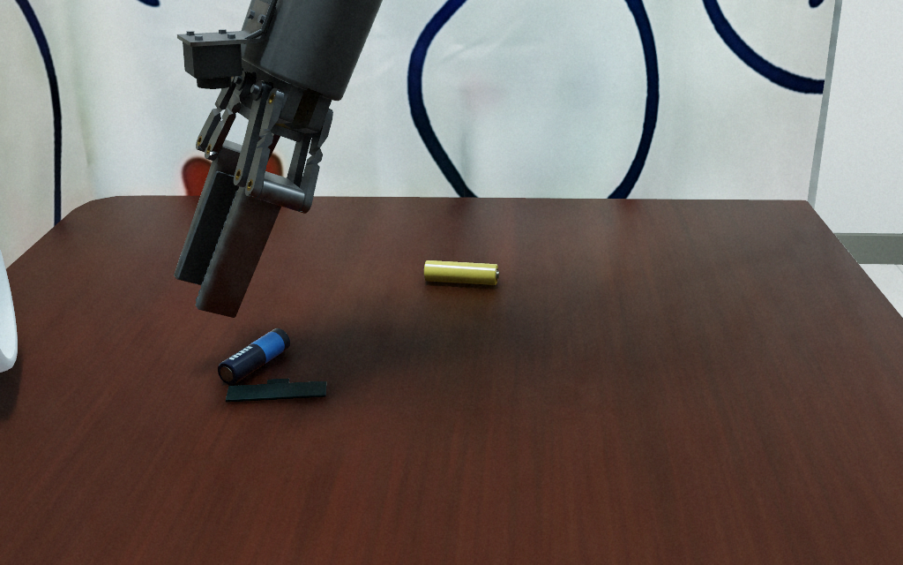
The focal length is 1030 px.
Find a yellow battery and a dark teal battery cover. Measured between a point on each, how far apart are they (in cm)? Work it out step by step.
Yellow battery: pixel (477, 271), depth ≈ 68.2 cm
Dark teal battery cover: pixel (279, 390), depth ≈ 55.7 cm
Offset across the image ≈ 12.9 cm
Depth offset = 68.2 − 55.7 = 12.5 cm
Straight-line distance = √(offset across the image² + depth offset²) = √(12.9² + 12.5²) = 18.0 cm
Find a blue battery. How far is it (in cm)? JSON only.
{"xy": [235, 366], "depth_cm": 56.2}
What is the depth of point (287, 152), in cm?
86.0
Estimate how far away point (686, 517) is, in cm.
45.3
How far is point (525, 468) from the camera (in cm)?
49.0
